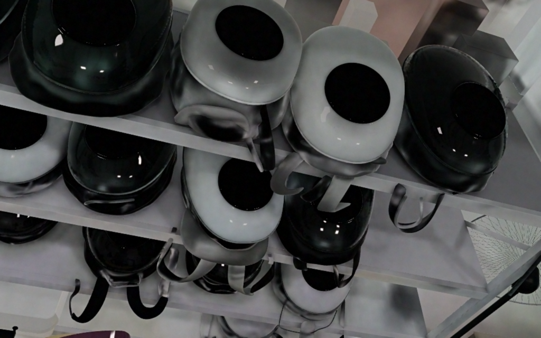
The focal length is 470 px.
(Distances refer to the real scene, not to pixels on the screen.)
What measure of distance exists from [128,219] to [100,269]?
37.5 centimetres

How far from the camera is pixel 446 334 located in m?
1.962

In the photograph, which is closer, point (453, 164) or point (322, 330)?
point (453, 164)

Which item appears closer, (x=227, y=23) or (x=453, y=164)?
(x=227, y=23)

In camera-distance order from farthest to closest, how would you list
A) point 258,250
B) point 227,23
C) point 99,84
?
point 258,250, point 227,23, point 99,84

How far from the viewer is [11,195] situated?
1.391 m

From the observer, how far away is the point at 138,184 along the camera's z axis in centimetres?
139.4

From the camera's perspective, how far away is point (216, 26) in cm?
113.5

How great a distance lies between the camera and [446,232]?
1895 millimetres

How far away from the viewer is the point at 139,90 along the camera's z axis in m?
1.149

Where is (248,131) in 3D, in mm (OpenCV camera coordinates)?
(-56, -94, 1189)

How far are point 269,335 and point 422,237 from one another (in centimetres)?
86.4

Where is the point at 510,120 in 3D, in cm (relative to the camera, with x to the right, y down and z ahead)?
(90.5, -18.5, 178.9)

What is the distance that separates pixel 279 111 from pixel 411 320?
1.311 m

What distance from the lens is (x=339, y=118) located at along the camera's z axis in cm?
119.0

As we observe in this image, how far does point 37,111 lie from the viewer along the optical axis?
1160 mm

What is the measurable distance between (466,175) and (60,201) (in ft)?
3.958
